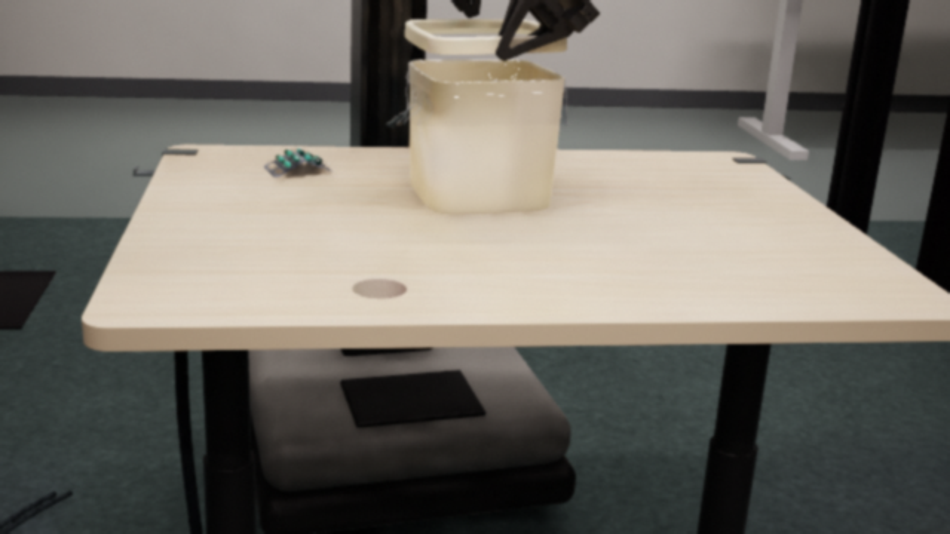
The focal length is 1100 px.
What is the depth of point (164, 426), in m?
1.979
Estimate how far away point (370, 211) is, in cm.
121.8
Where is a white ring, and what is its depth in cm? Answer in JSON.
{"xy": [446, 46], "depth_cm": 115.0}
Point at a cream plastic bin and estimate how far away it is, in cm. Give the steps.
Location: (524, 169)
Edges: (409, 169), (554, 169)
Size in pixels = 554 - 409 = 145 px
True size ≈ 17.7 cm
Depth = focal length * true size / size in pixels = 1100 * 17.7 / 145 = 134.3 cm
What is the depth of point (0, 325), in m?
2.336
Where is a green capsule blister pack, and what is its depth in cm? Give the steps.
Location: (297, 156)
Edges: (264, 165), (321, 158)
Size in pixels = sqrt((321 - 264)^2 + (165 - 158)^2) = 57 px
True size ≈ 7.4 cm
Depth = focal length * true size / size in pixels = 1100 * 7.4 / 57 = 142.8 cm
